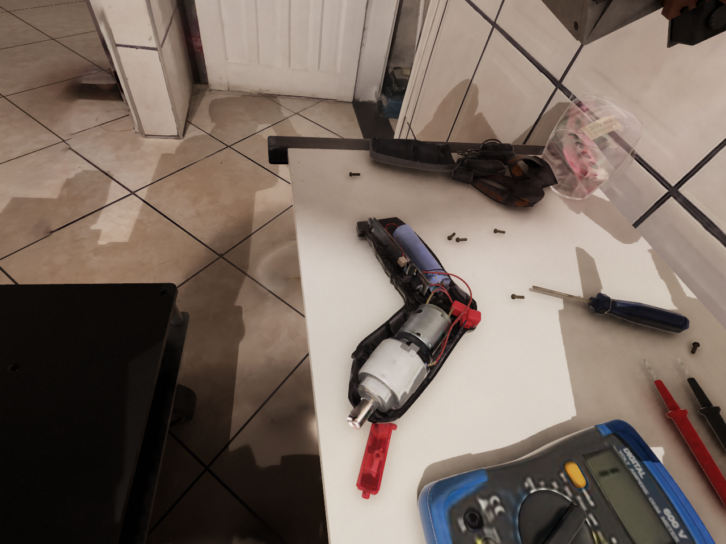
**How far is the spot at <171, 364> from me, looking through this camera? In meters, please. Format: JSON**
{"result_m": 0.581}

**how much further back is the clear container located at <582, 182> compared to the red multimeter probe located at <680, 413>
In meters, please. Format: JSON**
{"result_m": 0.143}

**Can you tell me whether the opened drill located at <405, 355> or the blue screwdriver located at <649, 317> is closer to the camera? Format: JSON**
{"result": "opened drill"}

**If I'm looking through this camera, how far away is the spot at <301, 276>? In meters, please. Format: JSON**
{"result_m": 0.291}

**Which sits further from the lens, the spot at <494, 445> or the spot at <724, 358>? Format: JSON**
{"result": "spot at <724, 358>"}

